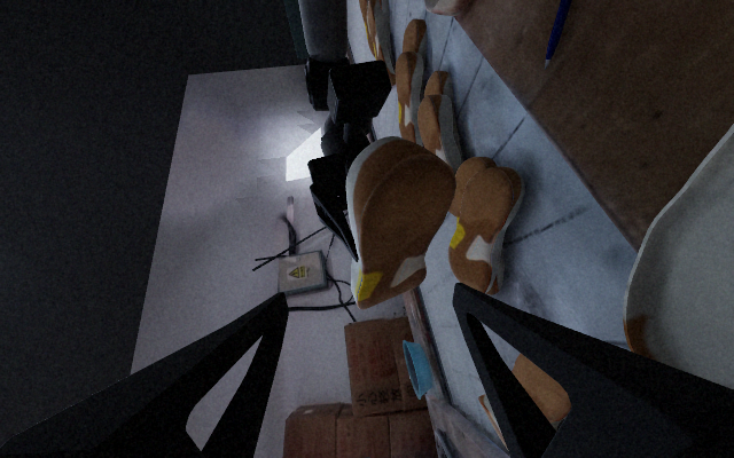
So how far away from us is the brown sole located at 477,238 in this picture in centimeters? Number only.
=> 36.3
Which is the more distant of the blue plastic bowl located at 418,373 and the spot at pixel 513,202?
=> blue plastic bowl located at 418,373
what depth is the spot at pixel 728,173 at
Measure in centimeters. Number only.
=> 10.9
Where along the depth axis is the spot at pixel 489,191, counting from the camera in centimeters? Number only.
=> 31.6
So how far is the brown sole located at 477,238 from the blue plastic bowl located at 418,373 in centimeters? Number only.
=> 77.4
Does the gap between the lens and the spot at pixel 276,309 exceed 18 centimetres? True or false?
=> False
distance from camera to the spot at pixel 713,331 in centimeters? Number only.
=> 12.1
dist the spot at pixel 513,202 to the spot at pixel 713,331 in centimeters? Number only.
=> 19.8
